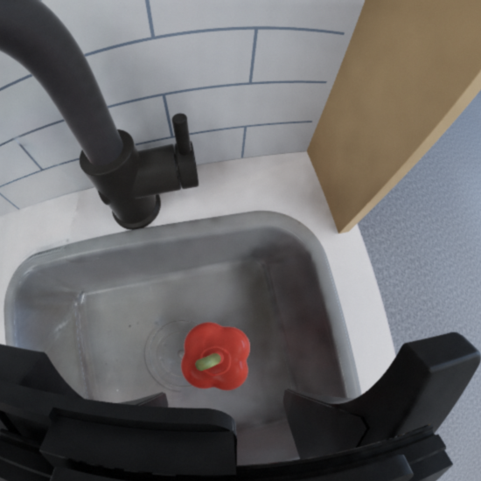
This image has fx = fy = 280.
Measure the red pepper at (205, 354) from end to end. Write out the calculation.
Actual size ≈ 4.1 cm
Opposite edges: (183, 353), (246, 358)
Apparent size = sqrt((246 - 183)^2 + (358 - 353)^2) = 63 px
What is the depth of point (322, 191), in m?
0.20
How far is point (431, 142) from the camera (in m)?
0.09
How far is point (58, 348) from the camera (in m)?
0.19
